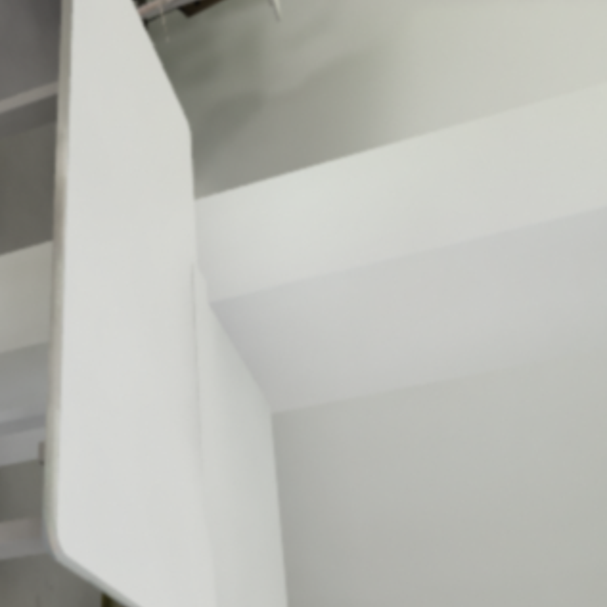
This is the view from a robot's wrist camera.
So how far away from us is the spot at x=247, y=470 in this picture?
1.88 metres
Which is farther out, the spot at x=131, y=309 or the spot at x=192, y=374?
the spot at x=192, y=374
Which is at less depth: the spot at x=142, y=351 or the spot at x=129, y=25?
the spot at x=142, y=351
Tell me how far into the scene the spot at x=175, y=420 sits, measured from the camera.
1.44 metres
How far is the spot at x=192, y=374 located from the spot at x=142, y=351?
0.27 metres
